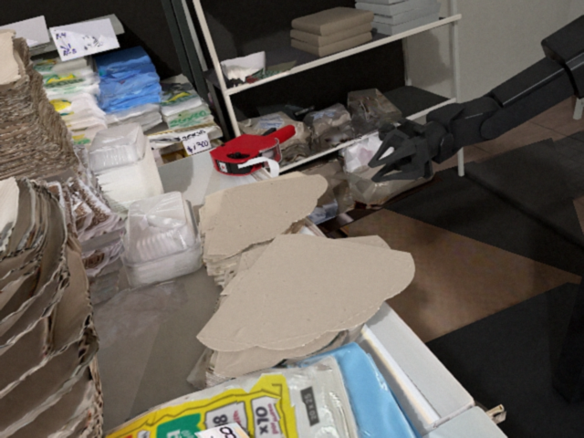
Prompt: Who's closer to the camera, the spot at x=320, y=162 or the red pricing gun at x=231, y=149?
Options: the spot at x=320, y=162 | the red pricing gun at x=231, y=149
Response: the red pricing gun at x=231, y=149

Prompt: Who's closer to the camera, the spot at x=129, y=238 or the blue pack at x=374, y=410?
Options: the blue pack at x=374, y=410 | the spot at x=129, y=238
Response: the blue pack at x=374, y=410

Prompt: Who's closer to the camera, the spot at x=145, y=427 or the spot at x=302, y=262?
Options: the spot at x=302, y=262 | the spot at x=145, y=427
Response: the spot at x=145, y=427

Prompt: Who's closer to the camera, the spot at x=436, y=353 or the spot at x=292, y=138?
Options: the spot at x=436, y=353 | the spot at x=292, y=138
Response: the spot at x=436, y=353

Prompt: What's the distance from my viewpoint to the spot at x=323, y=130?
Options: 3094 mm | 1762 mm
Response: 1762 mm

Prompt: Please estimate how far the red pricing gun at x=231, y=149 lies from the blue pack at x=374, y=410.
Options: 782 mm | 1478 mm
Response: 782 mm

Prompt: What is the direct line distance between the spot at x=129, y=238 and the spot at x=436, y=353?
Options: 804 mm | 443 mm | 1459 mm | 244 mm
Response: 804 mm

